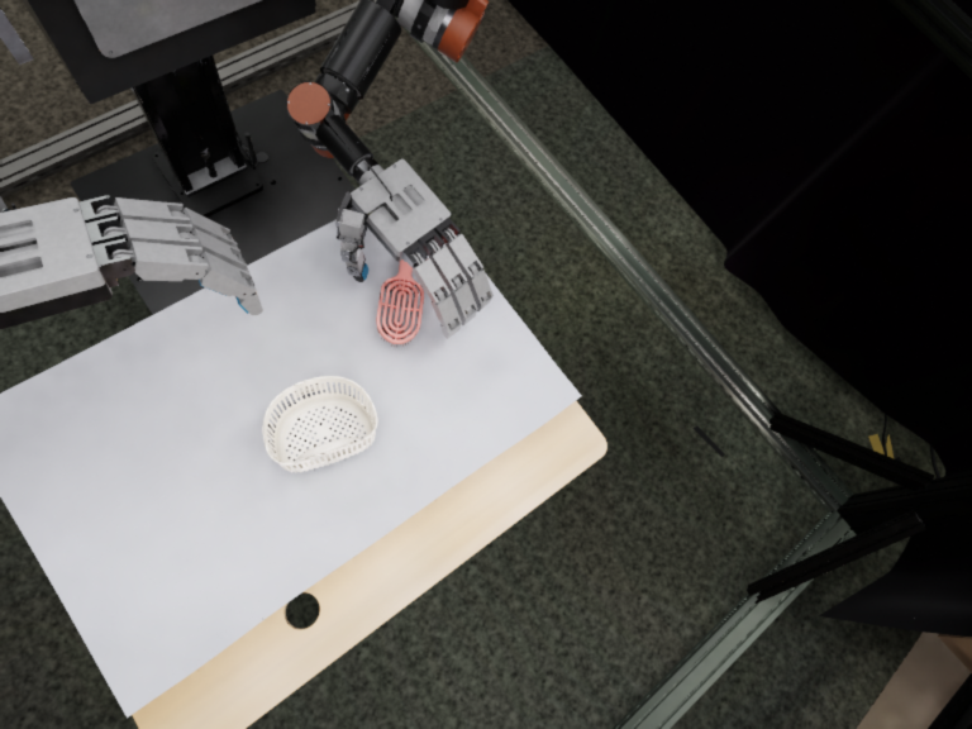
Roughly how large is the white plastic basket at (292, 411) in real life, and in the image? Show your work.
Actual span ≈ 16.0 cm
Opposite edges: (263, 440), (373, 403)
Apparent span = √((373 - 263)² + (440 - 403)²) = 116 px
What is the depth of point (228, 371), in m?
1.047
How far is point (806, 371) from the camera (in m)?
1.994
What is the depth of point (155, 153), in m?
1.461
